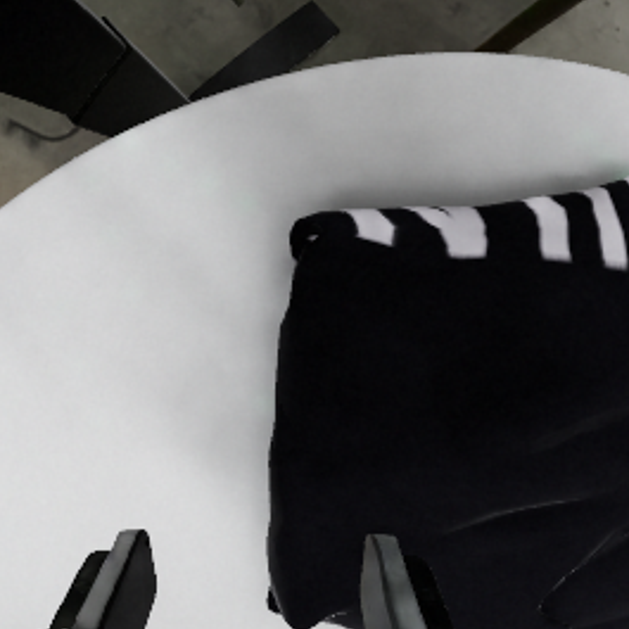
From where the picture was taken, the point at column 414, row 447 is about 5.8 inches away.
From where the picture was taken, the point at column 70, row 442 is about 6.7 inches away.
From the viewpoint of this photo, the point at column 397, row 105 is 6.1 inches away.
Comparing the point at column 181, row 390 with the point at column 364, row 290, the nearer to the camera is the point at column 364, row 290.
